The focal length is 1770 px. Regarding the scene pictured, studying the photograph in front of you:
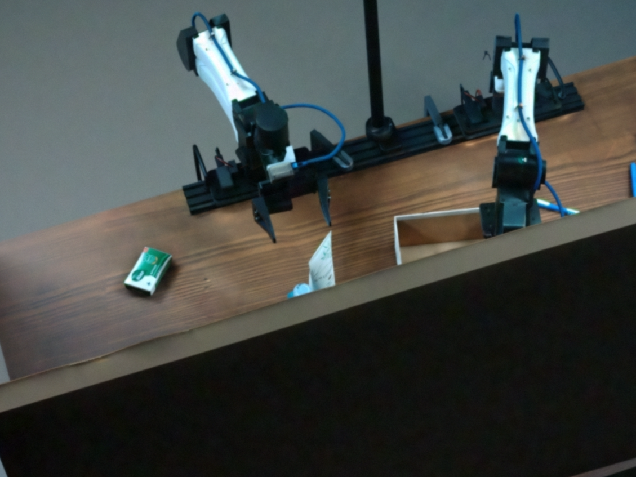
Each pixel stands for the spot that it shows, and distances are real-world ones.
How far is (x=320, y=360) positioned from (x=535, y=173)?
631 millimetres

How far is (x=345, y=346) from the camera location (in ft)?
7.979

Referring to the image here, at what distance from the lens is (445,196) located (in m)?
3.362

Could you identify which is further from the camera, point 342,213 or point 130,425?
point 342,213

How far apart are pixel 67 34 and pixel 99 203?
0.552m

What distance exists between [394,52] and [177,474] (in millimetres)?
2154

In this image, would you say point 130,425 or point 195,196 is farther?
point 195,196

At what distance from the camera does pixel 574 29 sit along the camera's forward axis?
455.2 cm

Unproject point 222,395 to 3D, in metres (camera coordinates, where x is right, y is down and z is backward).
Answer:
(-0.131, 0.215, -2.434)

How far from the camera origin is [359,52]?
178.48 inches

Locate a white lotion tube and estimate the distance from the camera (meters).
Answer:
[317, 280], 3.096 meters

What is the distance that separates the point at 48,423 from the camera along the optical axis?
2350mm

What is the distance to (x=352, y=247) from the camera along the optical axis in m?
3.304

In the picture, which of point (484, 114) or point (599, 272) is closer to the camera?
point (599, 272)

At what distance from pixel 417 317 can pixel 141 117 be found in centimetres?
212.6

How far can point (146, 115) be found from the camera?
4441mm

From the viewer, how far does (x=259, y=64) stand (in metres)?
4.521

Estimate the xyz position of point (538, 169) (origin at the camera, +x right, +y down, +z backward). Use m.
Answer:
(0.359, -0.113, -2.887)
